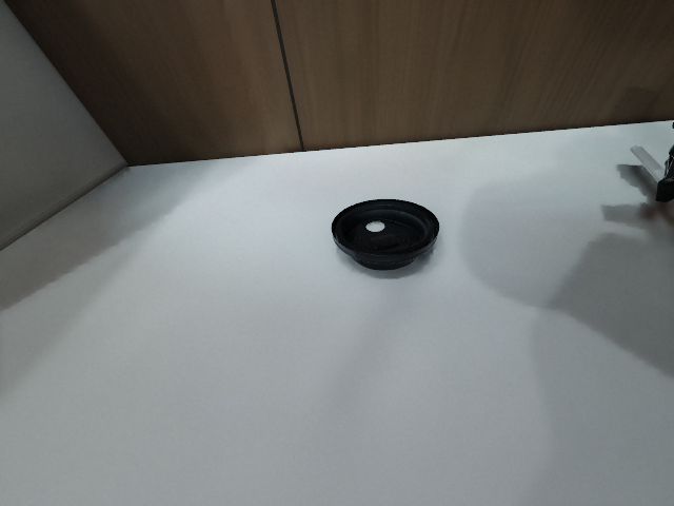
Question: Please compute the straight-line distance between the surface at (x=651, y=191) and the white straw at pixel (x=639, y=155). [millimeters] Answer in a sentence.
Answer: The straight-line distance between the surface at (x=651, y=191) and the white straw at pixel (x=639, y=155) is 45 mm.

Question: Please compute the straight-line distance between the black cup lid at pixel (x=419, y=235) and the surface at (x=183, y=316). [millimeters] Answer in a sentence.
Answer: The straight-line distance between the black cup lid at pixel (x=419, y=235) and the surface at (x=183, y=316) is 208 mm.

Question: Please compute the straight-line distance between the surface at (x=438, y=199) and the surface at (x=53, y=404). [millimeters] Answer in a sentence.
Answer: The straight-line distance between the surface at (x=438, y=199) and the surface at (x=53, y=404) is 344 mm.

